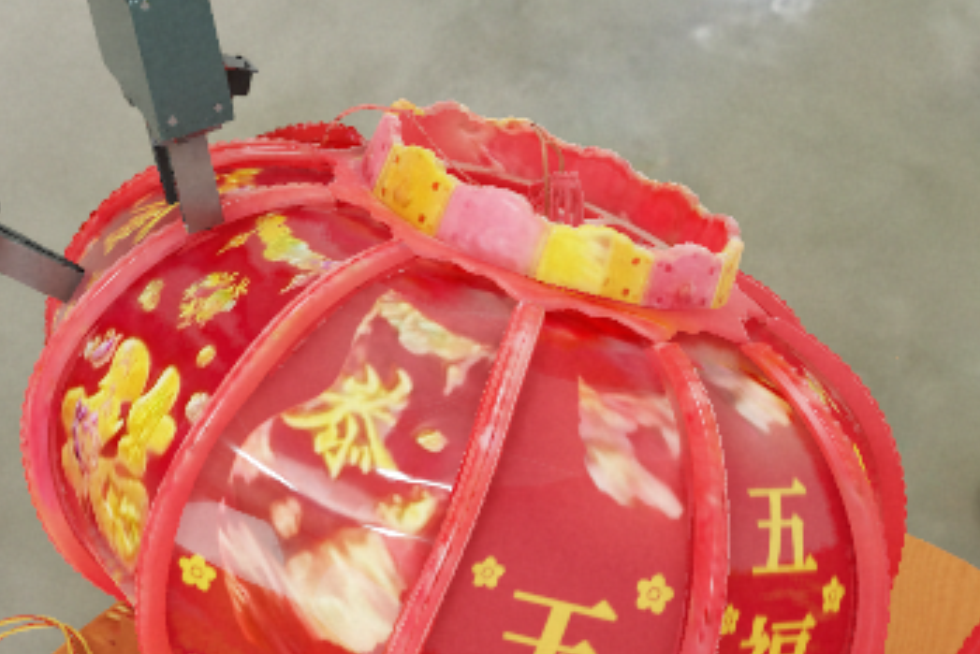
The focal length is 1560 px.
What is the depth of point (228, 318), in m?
0.91
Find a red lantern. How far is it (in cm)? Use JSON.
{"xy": [377, 453], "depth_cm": 85.0}
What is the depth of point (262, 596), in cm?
85.9
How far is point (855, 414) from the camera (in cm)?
104.4
